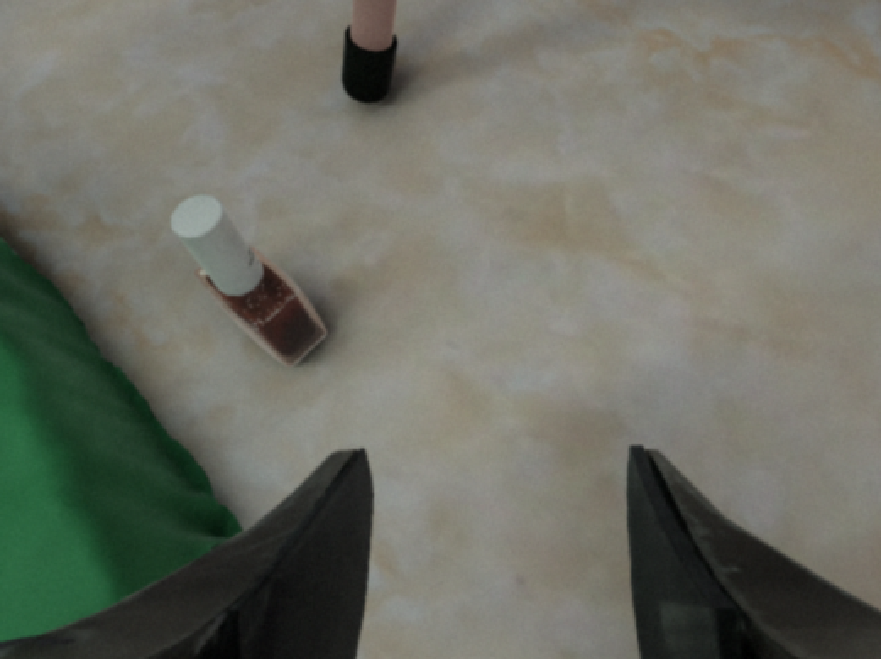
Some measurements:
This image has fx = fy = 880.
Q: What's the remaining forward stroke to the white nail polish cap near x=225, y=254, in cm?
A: ~11.0 cm
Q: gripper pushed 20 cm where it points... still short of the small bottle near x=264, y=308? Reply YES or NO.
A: NO
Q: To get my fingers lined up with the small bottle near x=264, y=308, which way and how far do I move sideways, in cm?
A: left 7.8 cm
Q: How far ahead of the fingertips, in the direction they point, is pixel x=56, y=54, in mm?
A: ~266 mm
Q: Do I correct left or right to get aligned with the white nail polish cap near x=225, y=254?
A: left
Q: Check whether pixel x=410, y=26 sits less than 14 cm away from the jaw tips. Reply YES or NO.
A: NO
